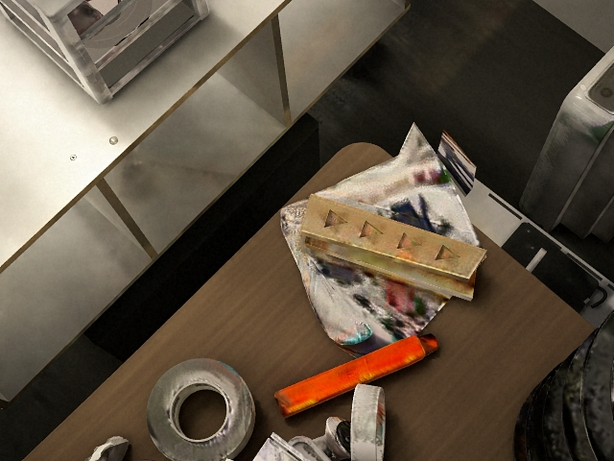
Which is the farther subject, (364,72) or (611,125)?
(364,72)

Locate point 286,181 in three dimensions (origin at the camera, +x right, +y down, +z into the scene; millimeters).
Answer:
(-36, -86, 1307)

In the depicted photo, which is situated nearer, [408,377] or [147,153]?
[408,377]

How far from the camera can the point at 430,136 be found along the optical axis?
68.60 inches

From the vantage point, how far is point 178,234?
3.818 feet

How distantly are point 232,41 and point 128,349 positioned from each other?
1.891 feet

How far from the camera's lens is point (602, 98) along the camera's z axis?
4.164ft

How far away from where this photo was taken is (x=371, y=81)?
5.899ft

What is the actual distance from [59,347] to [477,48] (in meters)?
1.213

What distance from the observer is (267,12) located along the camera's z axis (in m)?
0.937

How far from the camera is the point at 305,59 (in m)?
1.262

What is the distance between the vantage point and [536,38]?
5.966 ft

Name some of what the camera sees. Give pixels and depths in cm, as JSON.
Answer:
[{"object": "wooden block", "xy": [404, 259], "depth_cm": 84.5}, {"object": "gray duct tape roll", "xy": [203, 370], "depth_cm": 81.8}, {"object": "filament spool", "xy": [578, 450], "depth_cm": 62.2}, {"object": "crumpled white sheet", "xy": [360, 303], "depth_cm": 88.1}]

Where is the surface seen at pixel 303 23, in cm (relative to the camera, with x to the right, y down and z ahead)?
(-0.6, -35.2, 128.6)

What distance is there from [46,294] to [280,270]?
1.423ft

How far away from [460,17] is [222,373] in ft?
4.325

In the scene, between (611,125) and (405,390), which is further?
(611,125)

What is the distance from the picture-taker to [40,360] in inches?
43.39
